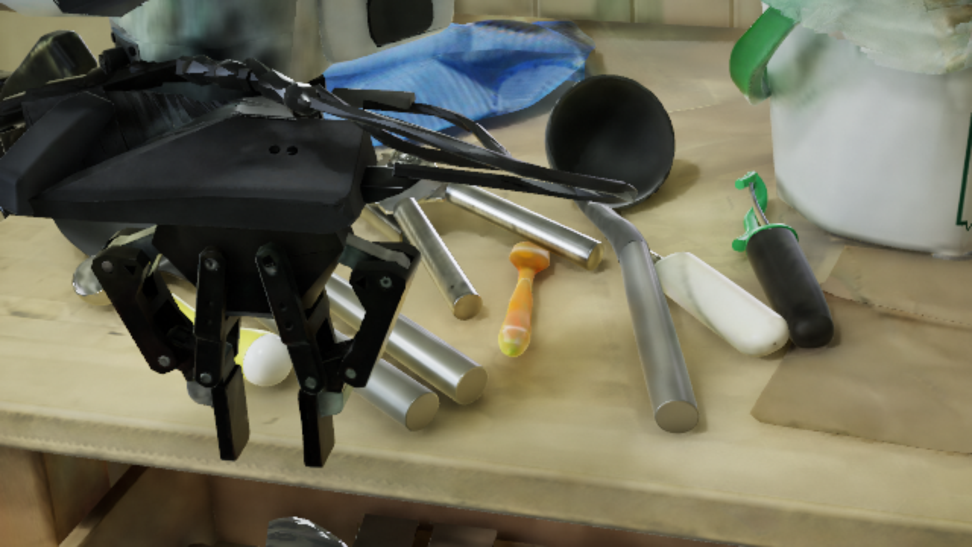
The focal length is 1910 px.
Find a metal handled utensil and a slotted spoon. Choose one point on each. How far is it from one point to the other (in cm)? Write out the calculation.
Metal handled utensil: at (418, 403), depth ≈ 93.2 cm
Slotted spoon: at (441, 369), depth ≈ 96.1 cm
Difference across the image ≈ 1.8 cm
Depth difference = 96.1 - 93.2 = 2.9 cm
Distance = √(difference across the image² + depth difference²) = √(1.8² + 2.9²) = 3.4 cm
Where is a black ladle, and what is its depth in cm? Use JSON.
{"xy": [594, 132], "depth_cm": 119.6}
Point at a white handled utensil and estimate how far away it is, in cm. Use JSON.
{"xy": [761, 336], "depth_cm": 98.0}
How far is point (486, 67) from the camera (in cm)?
134.4
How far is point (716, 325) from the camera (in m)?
1.005
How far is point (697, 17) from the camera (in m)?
1.530
